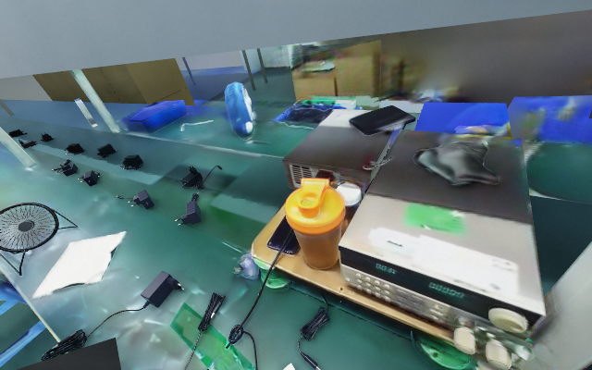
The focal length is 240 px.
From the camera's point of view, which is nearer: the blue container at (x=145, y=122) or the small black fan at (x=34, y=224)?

The small black fan

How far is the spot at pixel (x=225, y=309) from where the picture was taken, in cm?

50 centimetres

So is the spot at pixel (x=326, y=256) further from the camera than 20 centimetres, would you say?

Yes

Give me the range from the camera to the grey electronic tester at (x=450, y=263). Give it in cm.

30 centimetres

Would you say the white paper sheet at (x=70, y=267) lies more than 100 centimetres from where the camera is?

No

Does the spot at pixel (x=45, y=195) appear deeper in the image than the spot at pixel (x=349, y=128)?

Yes

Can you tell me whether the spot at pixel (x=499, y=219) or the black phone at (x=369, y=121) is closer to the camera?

The spot at pixel (x=499, y=219)

